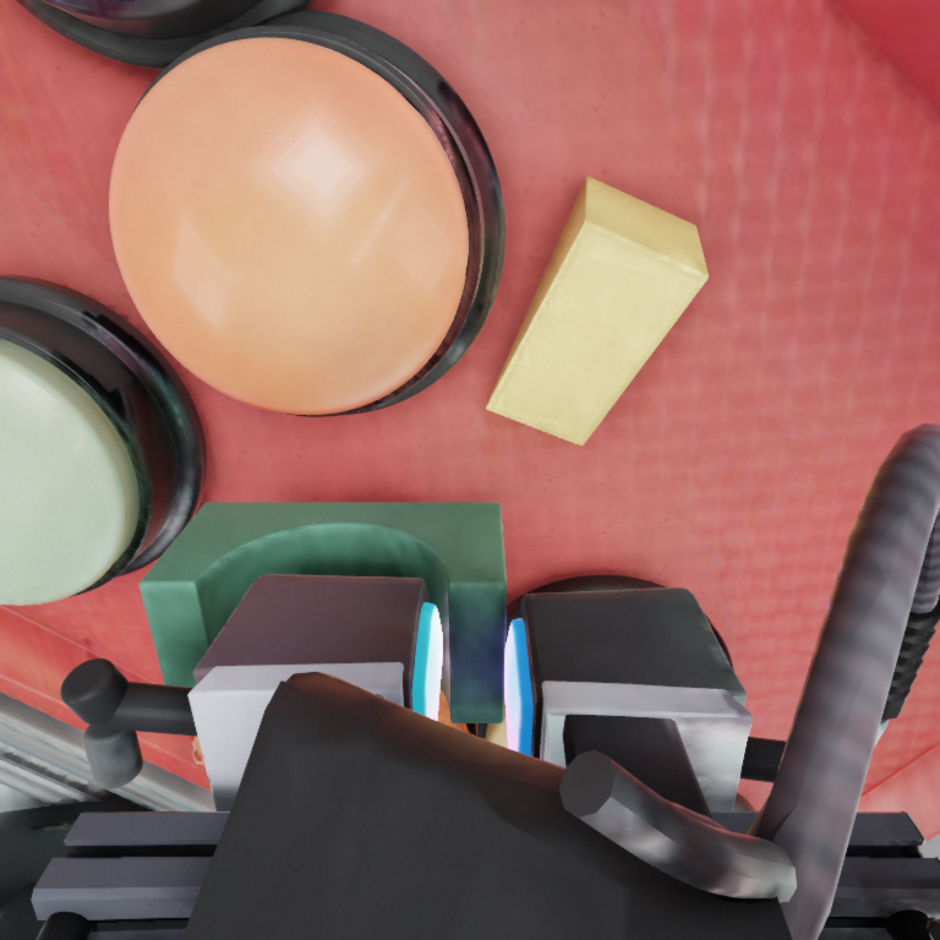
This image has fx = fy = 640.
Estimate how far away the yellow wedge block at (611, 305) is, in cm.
15.9
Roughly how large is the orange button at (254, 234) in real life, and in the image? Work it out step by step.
Real span ≈ 8.1 cm
Edges: (121, 274), (495, 164)
Apparent span = √((495 − 121)² + (274 − 164)²) = 390 px
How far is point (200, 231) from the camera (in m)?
0.12
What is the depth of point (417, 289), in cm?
12.8
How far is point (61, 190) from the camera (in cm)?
15.5
